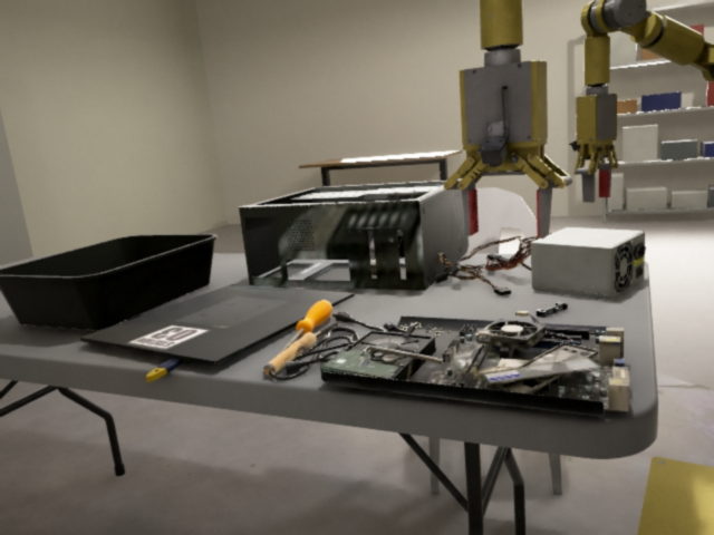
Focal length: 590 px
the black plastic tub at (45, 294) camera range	1.06 meters
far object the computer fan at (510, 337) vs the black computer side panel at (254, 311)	the black computer side panel
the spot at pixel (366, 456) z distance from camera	1.92 meters
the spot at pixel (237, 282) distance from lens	1.33 meters
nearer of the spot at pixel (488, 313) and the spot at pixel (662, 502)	the spot at pixel (488, 313)
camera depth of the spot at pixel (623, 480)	1.67 meters
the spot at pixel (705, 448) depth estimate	1.79 meters
